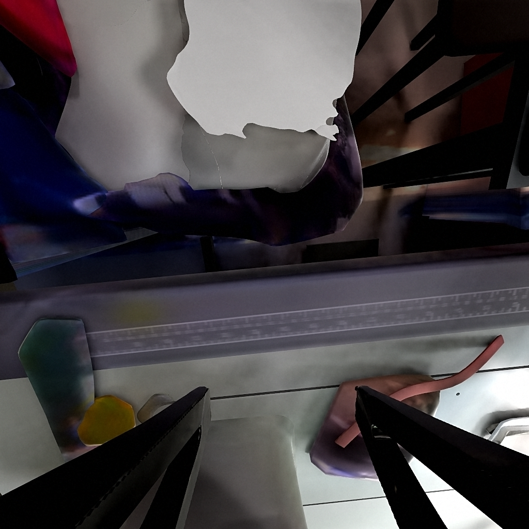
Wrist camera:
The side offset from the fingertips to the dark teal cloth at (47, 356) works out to eighteen centimetres left.
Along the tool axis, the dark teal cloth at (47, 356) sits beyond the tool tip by eight centimetres.
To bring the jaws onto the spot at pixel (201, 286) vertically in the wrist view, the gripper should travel three centimetres up.
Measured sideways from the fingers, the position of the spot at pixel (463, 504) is twenty-four centimetres right.
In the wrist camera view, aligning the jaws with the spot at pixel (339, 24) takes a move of seven centimetres right and twenty-eight centimetres up.
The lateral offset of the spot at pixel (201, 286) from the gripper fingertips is six centimetres left.
